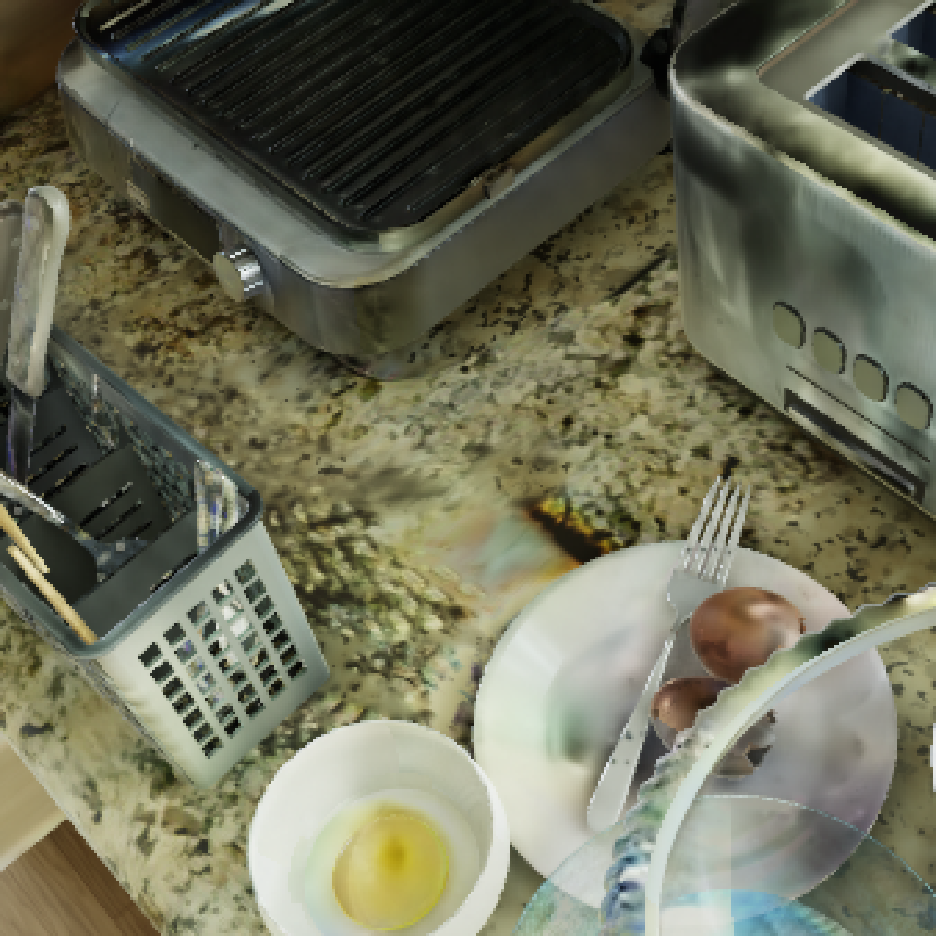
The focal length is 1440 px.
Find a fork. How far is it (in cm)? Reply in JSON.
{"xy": [621, 760], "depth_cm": 64.0}
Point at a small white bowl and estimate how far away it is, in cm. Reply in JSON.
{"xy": [330, 884], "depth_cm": 62.4}
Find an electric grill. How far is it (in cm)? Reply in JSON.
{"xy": [214, 81], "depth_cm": 83.7}
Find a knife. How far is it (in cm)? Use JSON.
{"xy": [29, 361], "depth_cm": 64.8}
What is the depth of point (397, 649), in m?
0.703
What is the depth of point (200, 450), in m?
0.602
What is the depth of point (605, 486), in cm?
74.6
